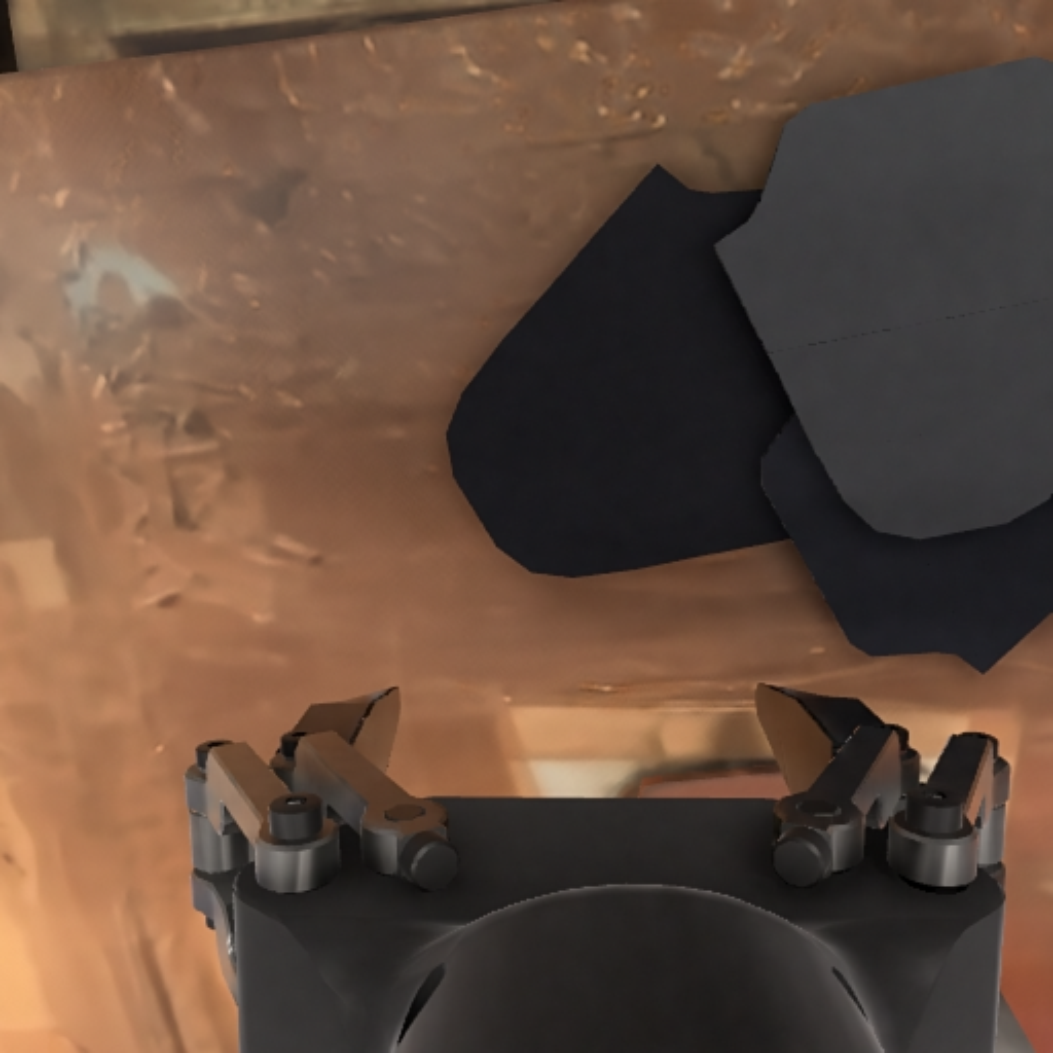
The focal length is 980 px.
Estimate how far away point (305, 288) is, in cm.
27.3
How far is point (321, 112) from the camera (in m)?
0.26
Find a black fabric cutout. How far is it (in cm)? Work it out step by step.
Position in the image: (687, 383)
Edges: (592, 234), (640, 569)
Size in the image = √((640 - 592)² + (569 - 234)²) = 338 px
Real size ≈ 9.5 cm
Distance = focal length · real size / size in the image = 980 · 9.5 / 338 = 27.5 cm
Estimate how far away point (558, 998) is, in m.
0.08
